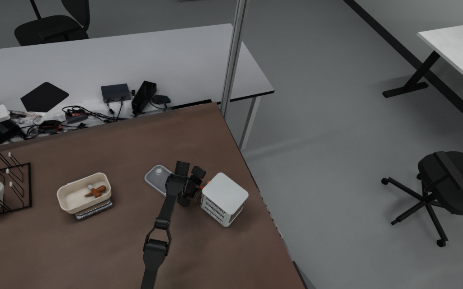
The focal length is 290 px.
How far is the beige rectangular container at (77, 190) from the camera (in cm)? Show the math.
Real size ≈ 12.4 cm
Edges: (79, 180), (89, 206)
Size in the image = sqrt((89 - 79)^2 + (206 - 180)^2) = 28 px
Distance from the camera = focal length * real size / size in the image = 290 * 12.4 / 28 = 128.4 cm
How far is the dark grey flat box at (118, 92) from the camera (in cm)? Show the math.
Real size ≈ 14.7 cm
Edges: (102, 95), (129, 91)
Size in the image = sqrt((129 - 102)^2 + (95 - 91)^2) = 27 px
Distance from the camera = focal length * real size / size in the image = 290 * 14.7 / 27 = 157.9 cm
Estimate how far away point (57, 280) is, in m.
1.109
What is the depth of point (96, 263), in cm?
116.1
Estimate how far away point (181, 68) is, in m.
1.905
